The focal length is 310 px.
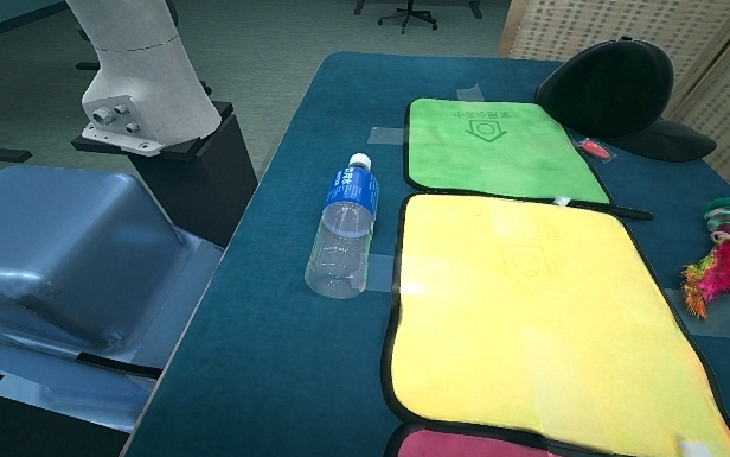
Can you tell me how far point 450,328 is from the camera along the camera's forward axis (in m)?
0.303

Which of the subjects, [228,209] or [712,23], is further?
[712,23]

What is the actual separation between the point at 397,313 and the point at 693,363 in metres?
0.273

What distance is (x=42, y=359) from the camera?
1.338 ft

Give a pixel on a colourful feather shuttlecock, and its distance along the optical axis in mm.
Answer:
(723, 226), 377 mm

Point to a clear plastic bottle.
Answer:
(356, 211)

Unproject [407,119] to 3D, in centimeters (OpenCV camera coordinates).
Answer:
(8.0, -20.6, 57.5)

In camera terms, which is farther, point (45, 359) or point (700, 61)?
point (700, 61)

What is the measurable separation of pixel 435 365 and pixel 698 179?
0.526 meters

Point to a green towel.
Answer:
(449,153)

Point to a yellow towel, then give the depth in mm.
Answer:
(463,298), 327 mm

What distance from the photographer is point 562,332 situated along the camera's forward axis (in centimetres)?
30.5

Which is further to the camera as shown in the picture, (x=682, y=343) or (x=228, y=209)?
(x=228, y=209)

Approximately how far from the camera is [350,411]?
0.864ft

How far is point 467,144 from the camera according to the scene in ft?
1.708

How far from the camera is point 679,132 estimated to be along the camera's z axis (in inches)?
20.67

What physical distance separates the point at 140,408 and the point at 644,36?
4.520 ft

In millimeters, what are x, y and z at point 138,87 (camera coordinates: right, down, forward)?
(-327, -204, 441)

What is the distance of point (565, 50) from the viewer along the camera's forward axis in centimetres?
81.0

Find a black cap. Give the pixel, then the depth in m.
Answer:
(640, 80), 0.476 m

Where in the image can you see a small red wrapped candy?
(600, 151)

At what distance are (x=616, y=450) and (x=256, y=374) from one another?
0.997ft

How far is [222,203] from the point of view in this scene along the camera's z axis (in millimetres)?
589
